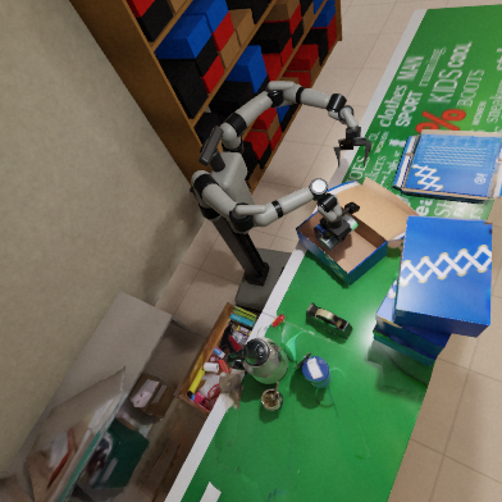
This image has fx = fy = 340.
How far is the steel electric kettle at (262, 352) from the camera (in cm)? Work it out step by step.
True size ≈ 14.1 cm
Edge pixels: (251, 375), (269, 339)
Size in pixels = √((269 − 251)² + (375 − 339)²) = 40 px
Depth = focal length × true size ÷ size in pixels = 340 × 14.1 ÷ 40 = 119.8 cm
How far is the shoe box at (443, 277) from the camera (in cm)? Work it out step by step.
True size ≈ 33.7 cm
Edge pixels: (441, 331), (447, 217)
Size in pixels = √((447 − 441)² + (331 − 217)²) = 114 px
Depth = focal length × true size ÷ size in pixels = 340 × 33.7 ÷ 114 = 100.5 cm
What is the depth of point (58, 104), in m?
1.755
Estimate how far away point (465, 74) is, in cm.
166.3
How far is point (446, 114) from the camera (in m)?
1.600
